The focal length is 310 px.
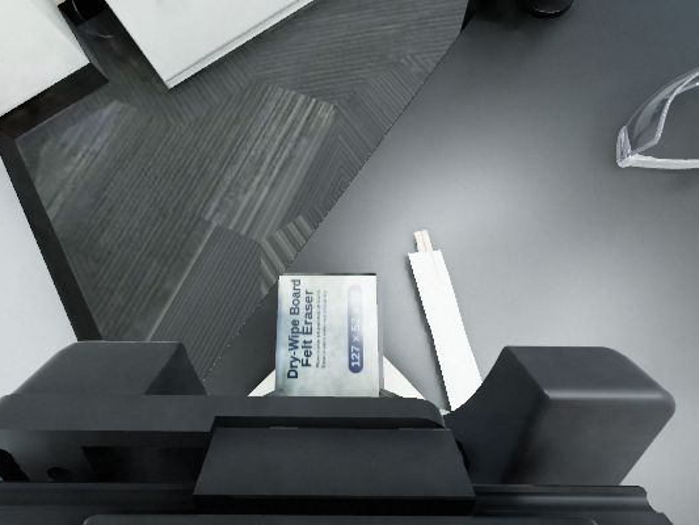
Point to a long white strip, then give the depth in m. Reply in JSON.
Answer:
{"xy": [449, 334], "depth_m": 0.196}

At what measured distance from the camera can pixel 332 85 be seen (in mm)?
1245

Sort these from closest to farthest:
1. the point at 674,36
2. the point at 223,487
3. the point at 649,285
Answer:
the point at 223,487 < the point at 649,285 < the point at 674,36

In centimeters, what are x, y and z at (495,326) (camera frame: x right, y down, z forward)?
(8.9, 4.0, 20.1)

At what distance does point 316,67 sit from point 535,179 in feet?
4.30

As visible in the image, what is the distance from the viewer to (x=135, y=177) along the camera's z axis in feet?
3.85

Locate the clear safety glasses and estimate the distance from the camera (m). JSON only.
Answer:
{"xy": [653, 108], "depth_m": 0.203}

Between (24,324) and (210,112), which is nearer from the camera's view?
(24,324)

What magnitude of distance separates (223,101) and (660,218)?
1.41 metres

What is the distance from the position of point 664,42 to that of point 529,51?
92 millimetres

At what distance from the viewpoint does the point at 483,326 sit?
0.659 ft

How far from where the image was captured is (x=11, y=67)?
1.06 metres

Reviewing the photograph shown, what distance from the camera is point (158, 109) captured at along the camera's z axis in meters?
1.25

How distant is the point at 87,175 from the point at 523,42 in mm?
1530

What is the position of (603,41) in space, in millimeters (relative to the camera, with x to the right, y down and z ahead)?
(189, -166, 247)

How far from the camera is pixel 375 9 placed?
52.42 inches

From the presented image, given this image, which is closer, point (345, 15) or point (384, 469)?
point (384, 469)

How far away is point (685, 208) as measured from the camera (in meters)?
0.21

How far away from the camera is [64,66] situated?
1.15 meters
